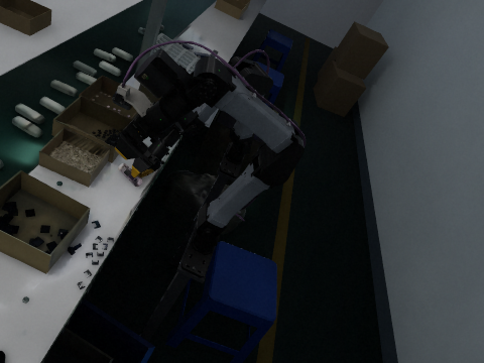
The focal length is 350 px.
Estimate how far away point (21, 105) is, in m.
1.167
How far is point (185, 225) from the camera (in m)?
2.117
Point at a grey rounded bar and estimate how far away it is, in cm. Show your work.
Location: (69, 91)
Edges: (51, 82), (77, 94)
Size in the image = sqrt((77 - 51)^2 + (94 - 82)^2) = 29 px
True size: about 10.4 cm
Distance from the camera = focal length * true size / size in the image = 350 * 10.4 / 29 = 125.5 cm
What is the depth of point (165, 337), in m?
1.617
